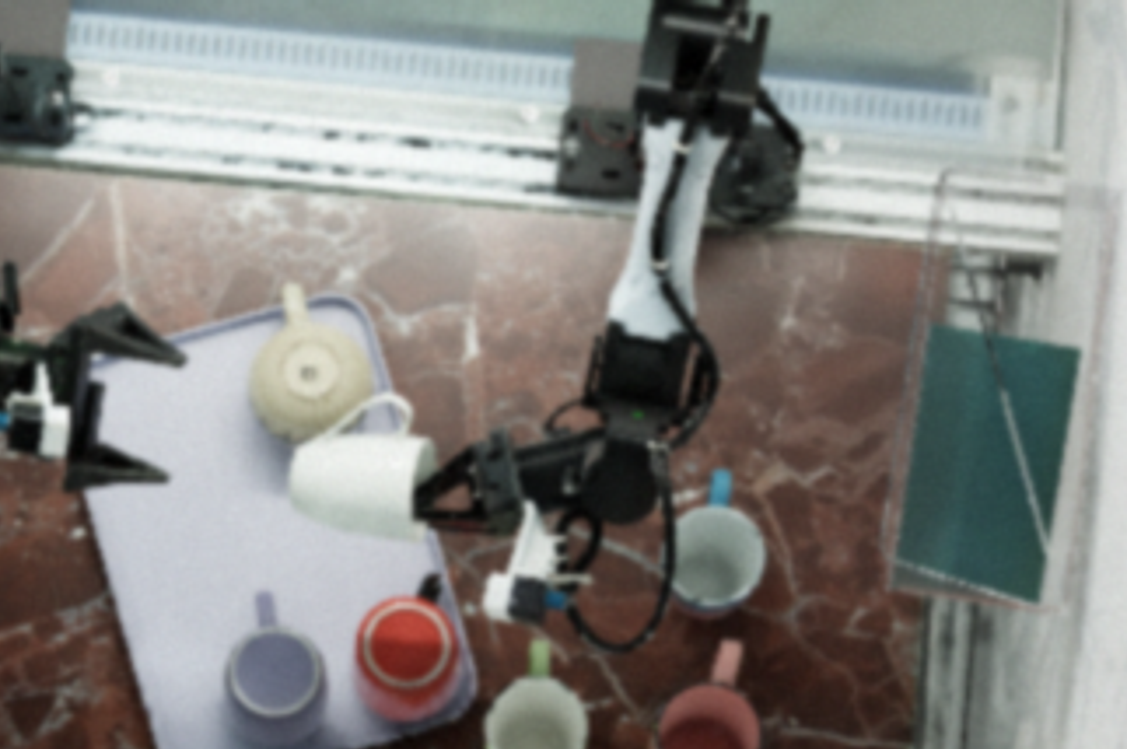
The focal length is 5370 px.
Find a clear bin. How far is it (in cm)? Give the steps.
Location: (1016, 239)
Edges: (972, 601), (1025, 175)
Apparent size = √((1025 − 972)² + (601 − 175)²) = 429 px
Real size ≈ 33.9 cm
Depth = focal length × real size ÷ apparent size = 5370 × 33.9 ÷ 429 = 424.3 cm
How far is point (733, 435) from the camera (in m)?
4.439
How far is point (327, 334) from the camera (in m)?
4.381
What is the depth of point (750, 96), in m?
4.021
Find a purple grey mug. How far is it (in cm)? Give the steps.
Location: (285, 705)
Edges: (276, 623), (276, 745)
Apparent size = 745 − 623 = 122 px
Real size ≈ 10.3 cm
Depth = focal length × real size ÷ apparent size = 5370 × 10.3 ÷ 122 = 453.4 cm
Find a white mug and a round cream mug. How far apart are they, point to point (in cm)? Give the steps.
White mug: at (341, 477), depth ≈ 415.9 cm
Round cream mug: at (313, 379), depth ≈ 436.8 cm
Offset across the image ≈ 9.5 cm
Depth offset = 436.8 − 415.9 = 20.9 cm
Total distance = √(offset across the image² + depth offset²) = √(9.5² + 20.9²) = 23.0 cm
